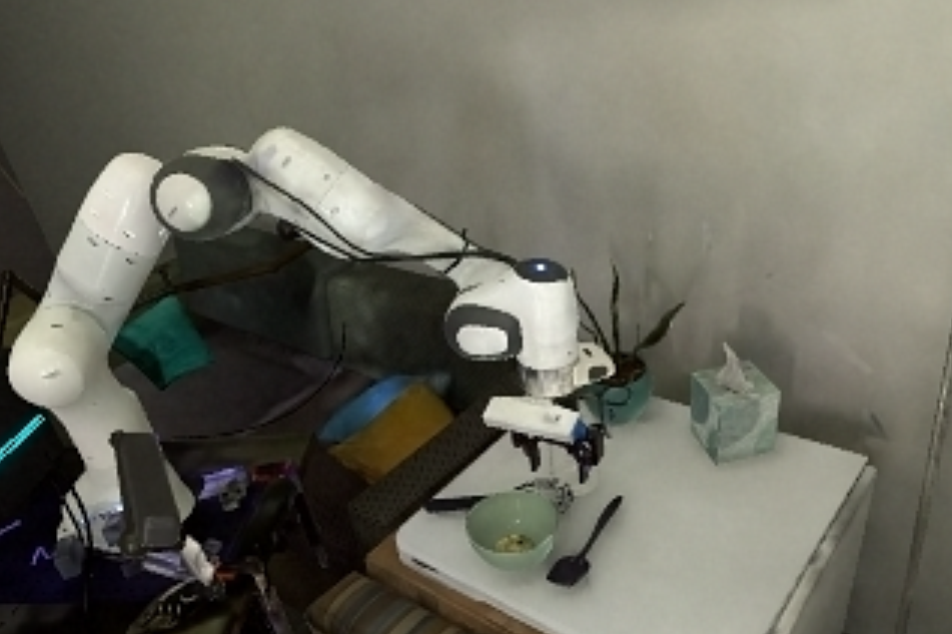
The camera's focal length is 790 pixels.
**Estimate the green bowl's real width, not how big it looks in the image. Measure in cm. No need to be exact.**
approx. 15 centimeters

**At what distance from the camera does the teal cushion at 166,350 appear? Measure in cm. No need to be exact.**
approx. 240 centimeters

